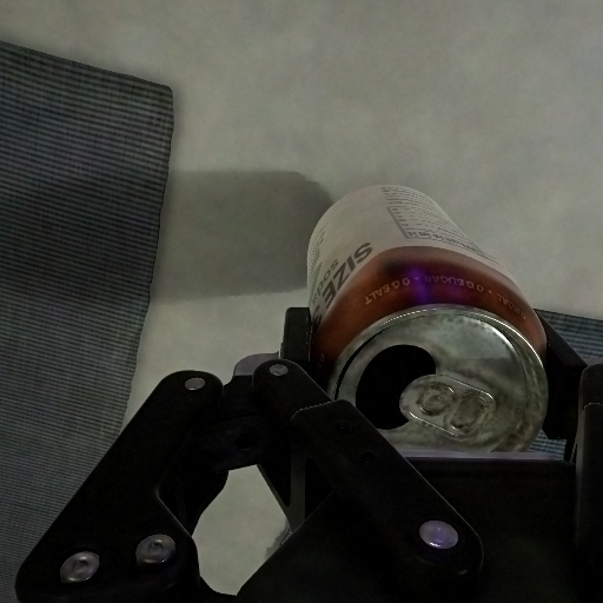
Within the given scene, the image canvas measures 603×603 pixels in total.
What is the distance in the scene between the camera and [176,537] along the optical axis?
77 mm

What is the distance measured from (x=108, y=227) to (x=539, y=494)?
0.819 ft

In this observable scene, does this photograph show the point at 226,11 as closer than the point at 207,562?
Yes

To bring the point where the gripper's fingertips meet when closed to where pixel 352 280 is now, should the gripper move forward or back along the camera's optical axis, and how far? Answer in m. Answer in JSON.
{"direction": "back", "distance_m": 0.032}

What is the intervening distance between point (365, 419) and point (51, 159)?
0.24 m

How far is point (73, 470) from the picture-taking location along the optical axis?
0.35 m

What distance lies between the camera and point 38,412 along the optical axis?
33.3cm

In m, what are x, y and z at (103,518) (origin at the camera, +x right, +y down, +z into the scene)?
(-0.030, 0.033, 0.080)

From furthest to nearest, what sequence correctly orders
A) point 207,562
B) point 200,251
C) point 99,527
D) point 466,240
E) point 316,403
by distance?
point 207,562, point 200,251, point 466,240, point 316,403, point 99,527

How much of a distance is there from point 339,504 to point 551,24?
242 mm

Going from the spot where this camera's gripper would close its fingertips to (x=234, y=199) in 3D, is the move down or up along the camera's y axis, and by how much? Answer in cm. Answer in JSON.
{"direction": "up", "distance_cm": 6.1}

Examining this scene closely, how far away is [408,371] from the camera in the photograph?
0.20 meters

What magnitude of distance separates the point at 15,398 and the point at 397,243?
285mm

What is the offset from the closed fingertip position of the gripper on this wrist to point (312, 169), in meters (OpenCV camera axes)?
(-0.028, -0.075, 0.096)

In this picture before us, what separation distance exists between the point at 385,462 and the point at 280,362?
0.04 meters

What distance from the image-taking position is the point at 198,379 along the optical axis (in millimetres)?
116

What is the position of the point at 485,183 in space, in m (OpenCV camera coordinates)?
(0.093, -0.060, 0.266)

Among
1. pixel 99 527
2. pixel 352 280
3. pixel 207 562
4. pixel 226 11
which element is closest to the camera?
pixel 99 527

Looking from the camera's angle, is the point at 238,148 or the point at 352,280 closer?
the point at 352,280

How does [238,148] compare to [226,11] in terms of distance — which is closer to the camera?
[226,11]

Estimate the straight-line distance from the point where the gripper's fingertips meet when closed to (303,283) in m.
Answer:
0.13

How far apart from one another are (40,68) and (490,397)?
0.806 ft

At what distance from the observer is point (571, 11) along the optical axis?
0.23 m

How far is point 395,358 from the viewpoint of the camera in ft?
0.71

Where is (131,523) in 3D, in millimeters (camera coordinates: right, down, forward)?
(-26, 33, 79)

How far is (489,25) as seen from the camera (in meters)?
0.24

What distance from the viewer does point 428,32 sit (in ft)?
0.79
